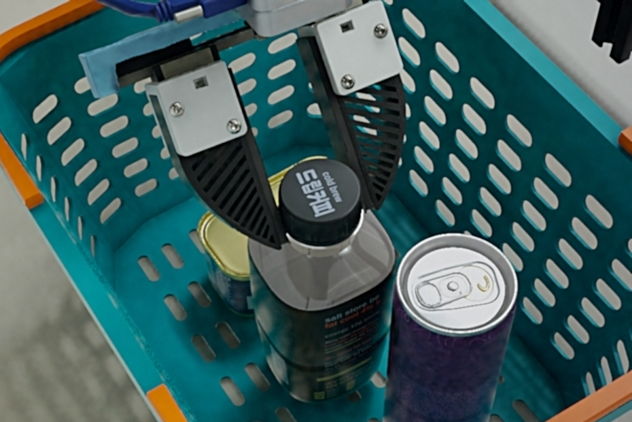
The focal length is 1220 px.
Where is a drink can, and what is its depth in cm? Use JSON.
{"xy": [458, 285], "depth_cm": 56.2}
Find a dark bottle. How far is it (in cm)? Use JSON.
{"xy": [309, 339], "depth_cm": 61.5}
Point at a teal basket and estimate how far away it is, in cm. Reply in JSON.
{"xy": [9, 73], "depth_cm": 65.4}
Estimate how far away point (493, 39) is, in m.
0.64
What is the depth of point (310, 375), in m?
0.65
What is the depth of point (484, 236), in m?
0.71
